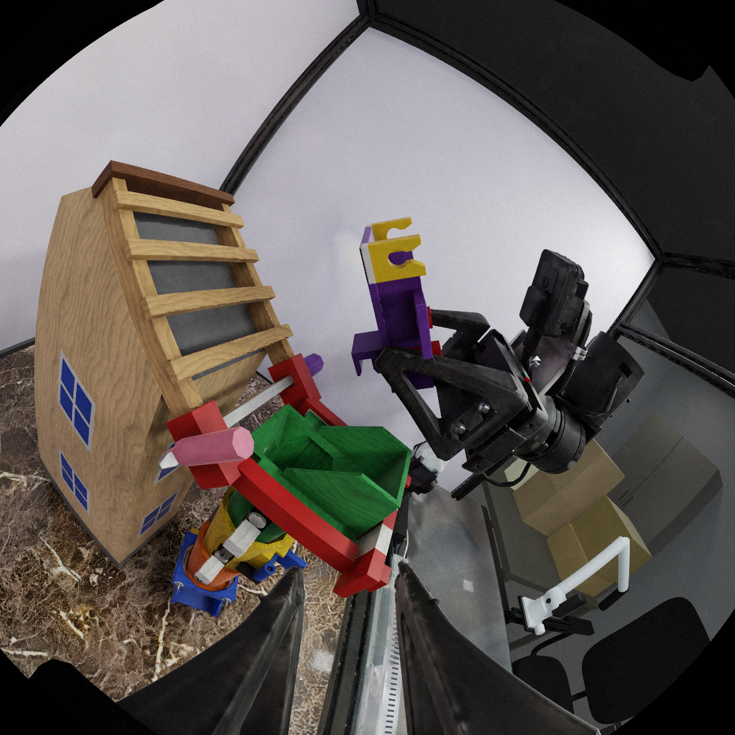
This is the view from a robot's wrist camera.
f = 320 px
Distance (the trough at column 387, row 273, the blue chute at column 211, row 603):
39.7 centimetres
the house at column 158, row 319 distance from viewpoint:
12.7 centimetres
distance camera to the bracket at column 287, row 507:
14.2 centimetres
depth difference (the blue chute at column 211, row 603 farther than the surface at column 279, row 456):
5.0 centimetres
